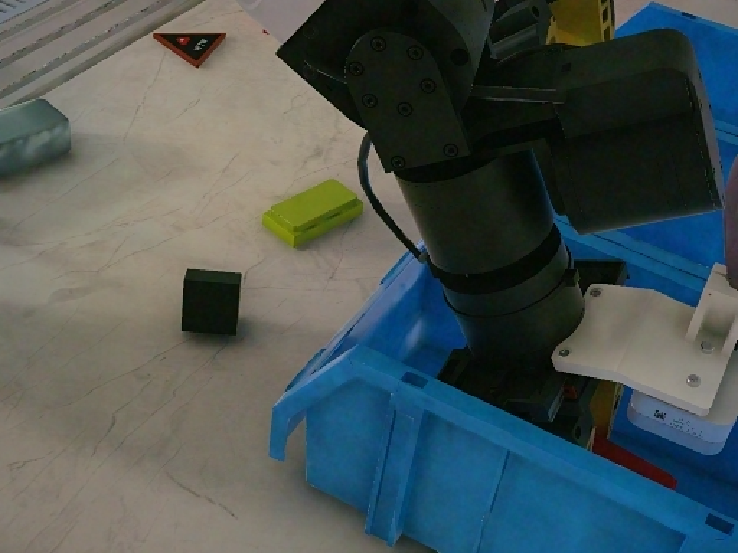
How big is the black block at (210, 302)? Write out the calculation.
Physical size ≈ 3.6 cm
Opposite edges: (208, 332), (213, 270)
Size in pixels = sqrt((213 - 208)^2 + (332 - 270)^2) = 62 px
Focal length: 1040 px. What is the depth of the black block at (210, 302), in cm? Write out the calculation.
Distance = focal length * physical size / size in pixels = 1040 * 3.6 / 62 = 60.4 cm
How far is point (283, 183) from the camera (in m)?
0.73
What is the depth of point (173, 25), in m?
0.88
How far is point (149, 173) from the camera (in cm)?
71.6
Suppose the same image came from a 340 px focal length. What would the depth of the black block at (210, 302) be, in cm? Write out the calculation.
Distance = focal length * physical size / size in pixels = 340 * 3.6 / 62 = 19.7 cm
